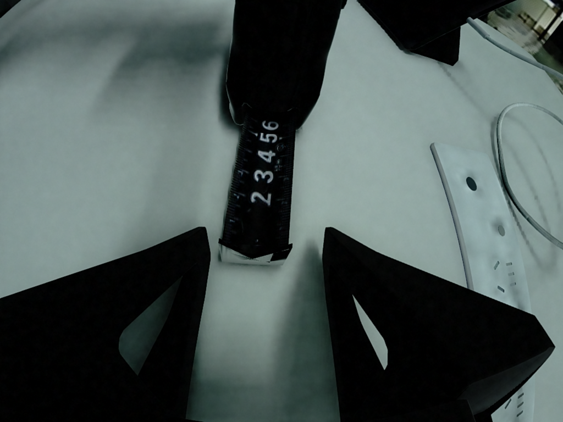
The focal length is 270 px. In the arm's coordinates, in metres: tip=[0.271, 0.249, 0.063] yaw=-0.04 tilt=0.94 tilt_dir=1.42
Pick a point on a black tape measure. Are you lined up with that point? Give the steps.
Black tape measure: pixel (262, 77)
Going straight down, the gripper lands at: (263, 248)
Offset right in the picture ≈ -0.005 m
Offset up in the picture ≈ 0.058 m
Picture right, in the arm's axes = (cos(yaw), sin(yaw)) = (cos(-0.04), sin(-0.04)) = (0.999, -0.040)
Picture up, in the arm's axes = (-sin(yaw), cos(yaw)) = (0.040, 0.999)
Move = offset right · picture right + offset up · picture up = -0.005 · (0.999, -0.040) + 0.058 · (0.040, 0.999) = (-0.003, 0.058) m
New position = tip + move = (0.271, 0.249) + (-0.003, 0.058) = (0.268, 0.307) m
Length of the move = √((-0.003)² + 0.058²) = 0.058 m
Lined up (within 0.02 m)? 0.058 ≥ 0.02, so no
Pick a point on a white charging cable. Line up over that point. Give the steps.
White charging cable: pixel (513, 105)
Going straight down, the gripper lands at: (263, 248)
Offset right in the picture ≈ 0.231 m
Offset up in the picture ≈ 0.133 m
Picture right, in the arm's axes = (cos(yaw), sin(yaw)) = (cos(-0.04), sin(-0.04)) = (0.999, -0.040)
Picture up, in the arm's axes = (-sin(yaw), cos(yaw)) = (0.040, 0.999)
Move = offset right · picture right + offset up · picture up = 0.231 · (0.999, -0.040) + 0.133 · (0.040, 0.999) = (0.236, 0.124) m
New position = tip + move = (0.271, 0.249) + (0.236, 0.124) = (0.507, 0.373) m
Length of the move = √(0.236² + 0.124²) = 0.267 m
Lined up before the move (within 0.02 m)? 0.267 ≥ 0.02, so no
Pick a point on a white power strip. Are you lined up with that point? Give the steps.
White power strip: pixel (474, 168)
Going straight down, the gripper lands at: (263, 248)
Offset right in the picture ≈ 0.135 m
Offset up in the picture ≈ 0.053 m
Picture right, in the arm's axes = (cos(yaw), sin(yaw)) = (cos(-0.04), sin(-0.04)) = (0.999, -0.040)
Picture up, in the arm's axes = (-sin(yaw), cos(yaw)) = (0.040, 0.999)
Move = offset right · picture right + offset up · picture up = 0.135 · (0.999, -0.040) + 0.053 · (0.040, 0.999) = (0.137, 0.048) m
New position = tip + move = (0.271, 0.249) + (0.137, 0.048) = (0.408, 0.297) m
Length of the move = √(0.137² + 0.048²) = 0.145 m
Lined up (within 0.02 m)? 0.145 ≥ 0.02, so no
